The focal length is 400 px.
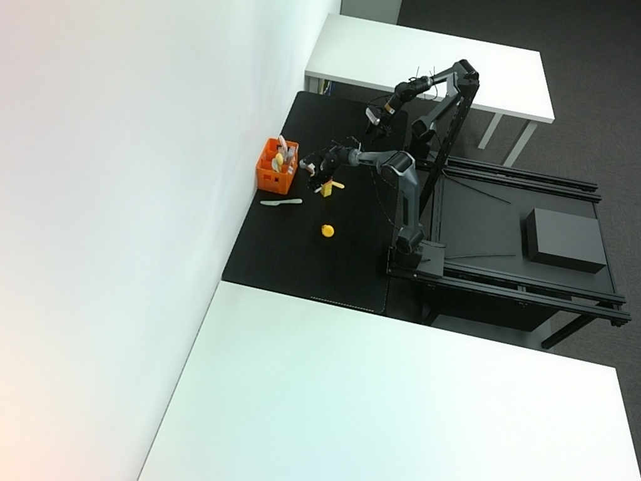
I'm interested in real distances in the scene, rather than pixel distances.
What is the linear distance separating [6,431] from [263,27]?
1259 millimetres

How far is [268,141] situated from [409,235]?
30.00 inches

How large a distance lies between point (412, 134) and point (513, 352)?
96.6cm

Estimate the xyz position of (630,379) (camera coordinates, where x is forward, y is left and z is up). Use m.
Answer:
(2.117, -1.651, -0.741)

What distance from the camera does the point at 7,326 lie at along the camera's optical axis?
51.6 cm

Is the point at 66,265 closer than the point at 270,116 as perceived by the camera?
Yes

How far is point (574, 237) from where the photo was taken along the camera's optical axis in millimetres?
1576

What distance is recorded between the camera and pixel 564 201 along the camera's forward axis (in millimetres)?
1783

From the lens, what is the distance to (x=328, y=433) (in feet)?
3.828

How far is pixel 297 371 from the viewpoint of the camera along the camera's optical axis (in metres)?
1.264

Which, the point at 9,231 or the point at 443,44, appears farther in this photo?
the point at 443,44

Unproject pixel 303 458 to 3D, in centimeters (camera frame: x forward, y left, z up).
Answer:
(112.4, 4.7, -61.5)

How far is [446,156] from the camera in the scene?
1.368 m

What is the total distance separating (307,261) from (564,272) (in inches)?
39.76

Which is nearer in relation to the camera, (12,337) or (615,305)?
(12,337)

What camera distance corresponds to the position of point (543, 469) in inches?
45.62

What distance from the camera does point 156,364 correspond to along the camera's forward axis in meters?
1.033
